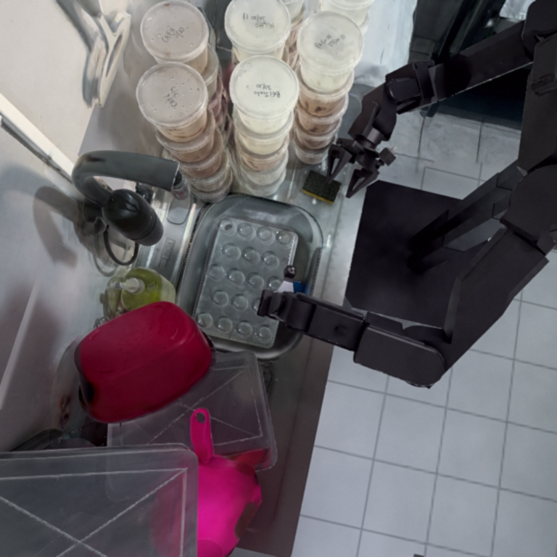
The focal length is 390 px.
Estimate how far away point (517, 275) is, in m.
0.680
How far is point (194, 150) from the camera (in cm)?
74.1
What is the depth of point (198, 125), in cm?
70.6
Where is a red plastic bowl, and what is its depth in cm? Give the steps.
Location: (112, 389)
Opposite edges: (78, 391), (205, 333)
Size in pixels = √((205 − 78)² + (391 − 333)²) = 140 px
True size ≈ 23.8 cm
Depth = focal length × true size / size in pixels = 390 × 23.8 / 140 = 66.3 cm
